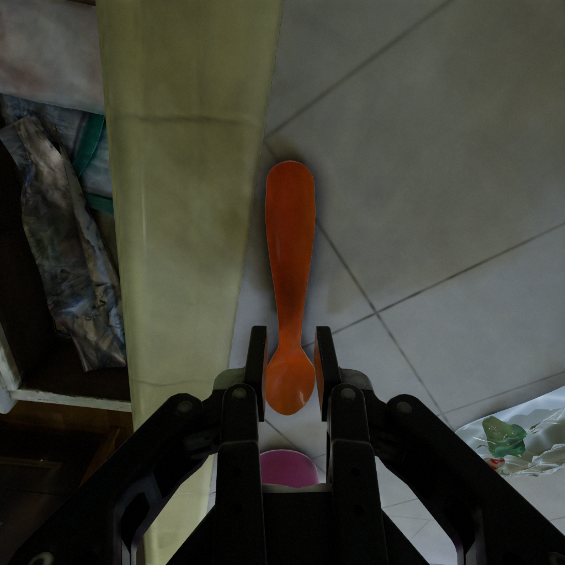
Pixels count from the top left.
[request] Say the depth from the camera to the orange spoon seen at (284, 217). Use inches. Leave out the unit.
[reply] 5.6
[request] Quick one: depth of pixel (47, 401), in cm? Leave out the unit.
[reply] 39.8
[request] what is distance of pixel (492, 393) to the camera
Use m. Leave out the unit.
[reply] 0.213
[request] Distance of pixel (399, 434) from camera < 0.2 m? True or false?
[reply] true
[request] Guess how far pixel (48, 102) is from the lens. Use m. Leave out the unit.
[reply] 0.271
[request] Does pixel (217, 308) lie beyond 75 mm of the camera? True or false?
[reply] true
